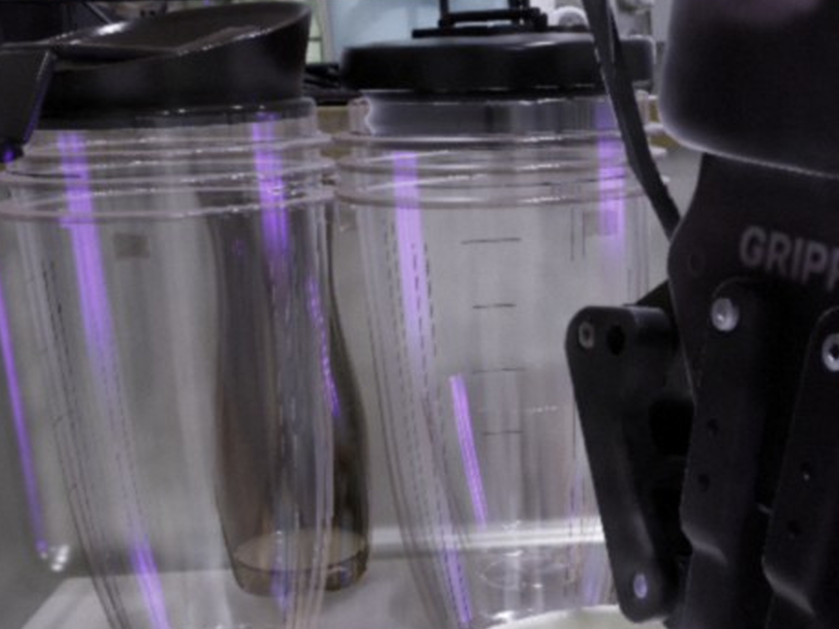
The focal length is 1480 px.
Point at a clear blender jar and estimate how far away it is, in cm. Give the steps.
Position in the image: (173, 208)
Opposite edges: (53, 423), (331, 410)
Span in the image = sqrt((331 - 53)^2 + (423 - 410)^2) = 278 px
Actual span: about 8.3 cm
Distance from the camera = focal length * actual span / span in the image = 1480 * 8.3 / 278 = 44.2 cm
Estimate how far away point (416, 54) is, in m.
0.409
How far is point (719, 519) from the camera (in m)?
0.232
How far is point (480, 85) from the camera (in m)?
0.408
